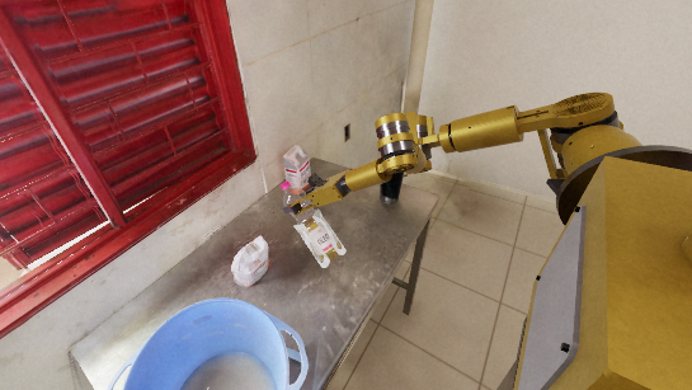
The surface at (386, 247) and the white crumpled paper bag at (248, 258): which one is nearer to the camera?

the white crumpled paper bag at (248, 258)

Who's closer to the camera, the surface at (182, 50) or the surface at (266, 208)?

the surface at (182, 50)

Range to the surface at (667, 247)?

33.0 centimeters

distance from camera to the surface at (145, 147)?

84.6 centimeters

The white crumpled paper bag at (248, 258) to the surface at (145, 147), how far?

48.1 centimeters

